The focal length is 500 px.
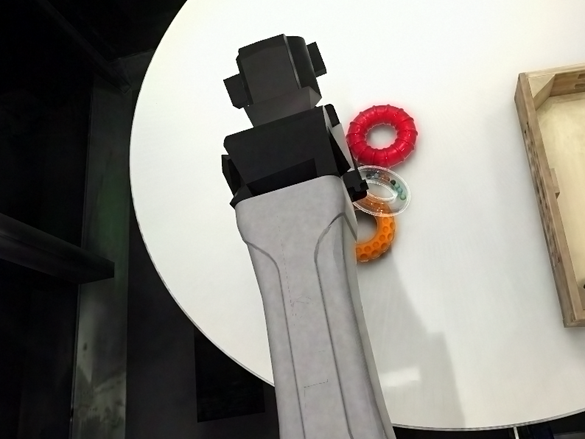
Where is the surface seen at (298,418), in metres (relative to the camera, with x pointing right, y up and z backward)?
(0.003, -0.091, -0.233)

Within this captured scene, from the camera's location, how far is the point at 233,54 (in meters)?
0.81

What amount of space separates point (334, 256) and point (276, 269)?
31 mm

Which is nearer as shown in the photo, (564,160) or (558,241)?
(558,241)

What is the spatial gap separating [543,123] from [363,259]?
0.29 metres

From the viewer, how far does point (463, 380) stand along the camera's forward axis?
0.54 meters

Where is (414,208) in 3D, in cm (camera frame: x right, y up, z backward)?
(15.5, 1.5, -62.9)

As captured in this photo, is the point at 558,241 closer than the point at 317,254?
No

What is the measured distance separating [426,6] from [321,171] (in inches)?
22.56

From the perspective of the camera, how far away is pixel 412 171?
2.123ft

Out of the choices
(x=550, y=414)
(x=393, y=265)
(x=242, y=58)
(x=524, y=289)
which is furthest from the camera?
(x=393, y=265)

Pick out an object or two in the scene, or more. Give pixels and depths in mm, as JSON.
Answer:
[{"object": "clear ring", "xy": [384, 208], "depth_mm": 587}, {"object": "red ring", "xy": [385, 113], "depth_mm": 659}]

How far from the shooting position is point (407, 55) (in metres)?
0.71

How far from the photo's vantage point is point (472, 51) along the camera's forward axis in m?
0.69

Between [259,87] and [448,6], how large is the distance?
1.648 ft

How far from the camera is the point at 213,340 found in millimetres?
643

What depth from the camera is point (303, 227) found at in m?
0.27

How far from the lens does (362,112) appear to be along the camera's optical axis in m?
0.67
